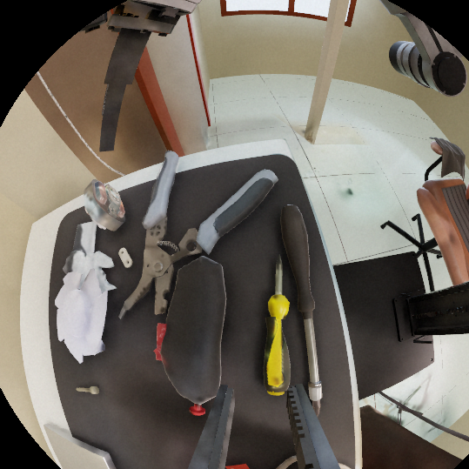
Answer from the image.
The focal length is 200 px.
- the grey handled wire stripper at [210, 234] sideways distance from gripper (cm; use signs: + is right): -4.3
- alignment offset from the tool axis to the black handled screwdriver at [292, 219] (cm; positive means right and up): [2.7, 9.9]
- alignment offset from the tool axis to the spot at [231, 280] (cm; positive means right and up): [-2.5, 4.8]
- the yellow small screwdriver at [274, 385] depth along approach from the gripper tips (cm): 4.5
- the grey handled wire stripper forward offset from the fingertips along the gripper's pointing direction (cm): 8.6
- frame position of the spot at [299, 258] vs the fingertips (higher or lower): higher
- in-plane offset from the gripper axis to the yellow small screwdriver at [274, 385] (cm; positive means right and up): [1.1, -2.6]
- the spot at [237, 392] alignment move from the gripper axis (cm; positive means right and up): [-1.9, -4.5]
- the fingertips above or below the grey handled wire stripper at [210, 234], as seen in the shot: below
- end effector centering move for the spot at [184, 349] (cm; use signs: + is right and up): [-5.4, 0.3]
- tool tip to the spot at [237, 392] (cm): 7.7
